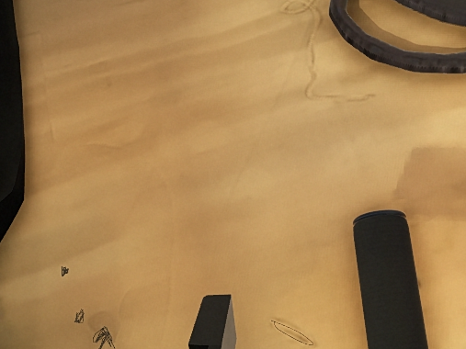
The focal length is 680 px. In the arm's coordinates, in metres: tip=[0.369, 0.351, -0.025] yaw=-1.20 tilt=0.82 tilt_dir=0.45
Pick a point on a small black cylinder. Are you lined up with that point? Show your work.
Small black cylinder: at (386, 230)
Spot straight below the gripper: (372, 338)
Error right in the image ≈ 0.005 m
Error up in the image ≈ 0.036 m
Image right, in the arm's axes = (cos(yaw), sin(yaw)) = (cos(-1.20), sin(-1.20)) = (0.362, -0.932)
Image up, in the arm's axes = (-sin(yaw), cos(yaw)) = (0.932, 0.362)
Move = error right × image right + error up × image up = 0.005 × (0.362, -0.932) + 0.036 × (0.932, 0.362) = (0.035, 0.008) m
Goal = tip + move = (0.369, 0.351) + (0.035, 0.008) = (0.404, 0.359) m
Distance to move = √(0.035² + 0.008²) = 0.036 m
Lined up (within 0.02 m)? 0.036 ≥ 0.02, so no
